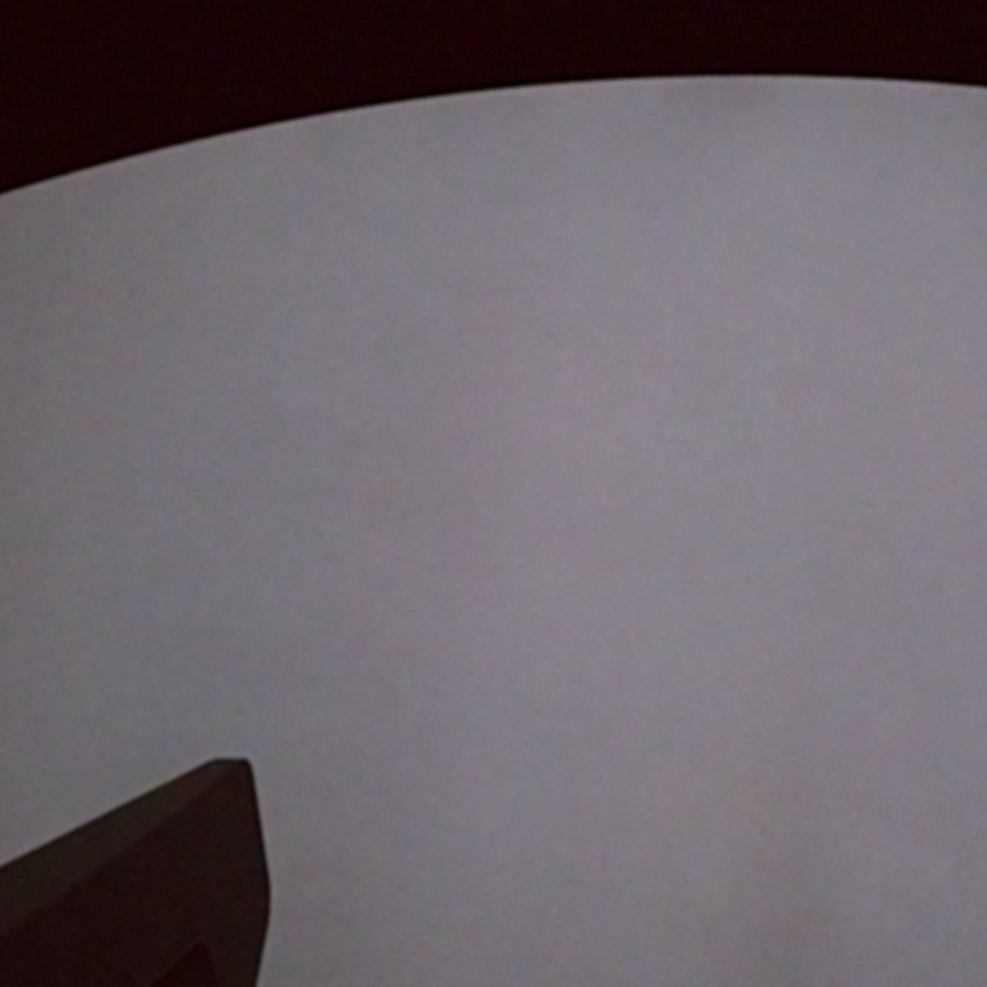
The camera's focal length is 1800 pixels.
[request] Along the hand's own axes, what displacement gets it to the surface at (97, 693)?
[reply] left 12.1 cm / down 8.9 cm / forward 15.5 cm
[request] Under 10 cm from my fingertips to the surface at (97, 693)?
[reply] no
